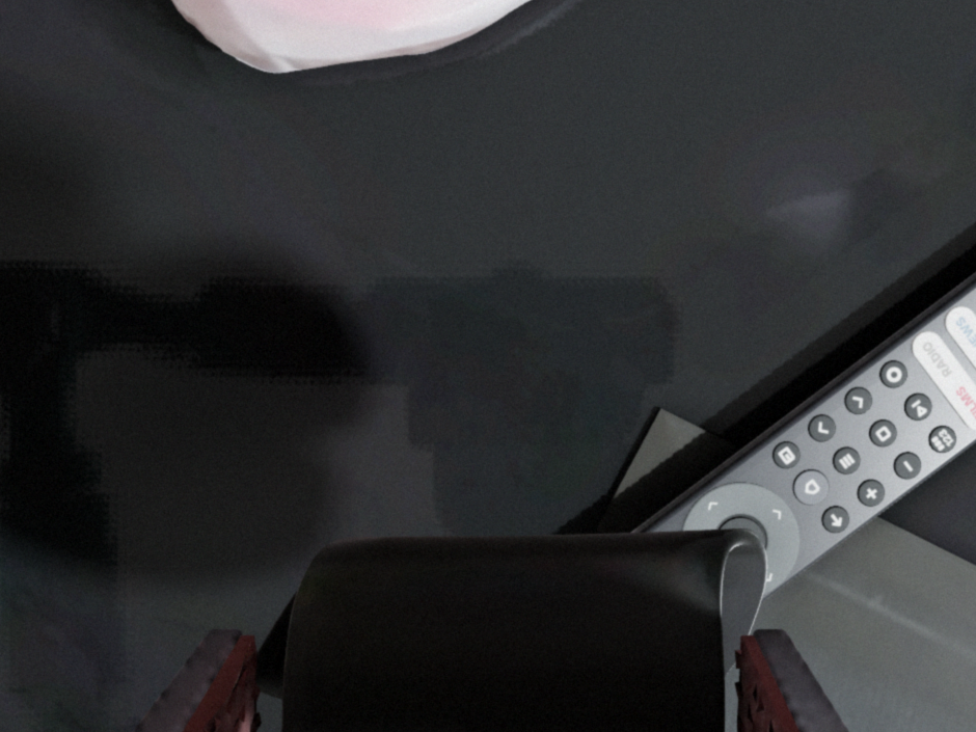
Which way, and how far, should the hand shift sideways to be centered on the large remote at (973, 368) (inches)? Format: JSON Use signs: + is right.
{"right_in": 4.9}
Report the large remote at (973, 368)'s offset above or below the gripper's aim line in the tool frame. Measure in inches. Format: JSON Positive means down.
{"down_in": -1.1}
